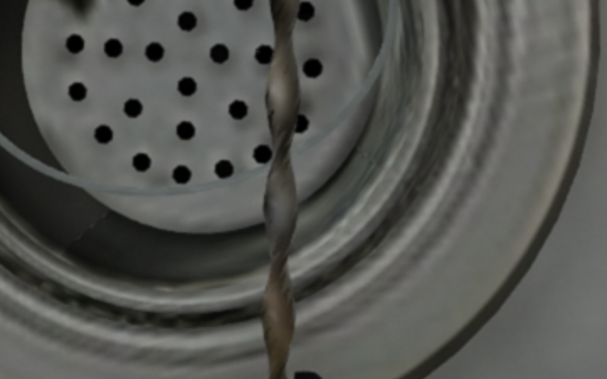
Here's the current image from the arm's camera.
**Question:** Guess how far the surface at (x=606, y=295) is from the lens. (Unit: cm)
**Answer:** 11.6 centimeters

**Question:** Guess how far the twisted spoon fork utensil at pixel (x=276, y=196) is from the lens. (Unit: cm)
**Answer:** 10.0 centimeters

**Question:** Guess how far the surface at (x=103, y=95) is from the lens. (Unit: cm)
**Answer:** 14.7 centimeters

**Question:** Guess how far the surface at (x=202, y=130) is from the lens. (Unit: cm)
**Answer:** 14.8 centimeters

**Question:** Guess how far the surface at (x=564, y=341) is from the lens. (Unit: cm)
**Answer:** 11.6 centimeters

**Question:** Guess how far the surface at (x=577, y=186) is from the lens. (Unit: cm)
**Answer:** 11.4 centimeters

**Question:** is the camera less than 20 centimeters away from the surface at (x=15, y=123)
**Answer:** yes

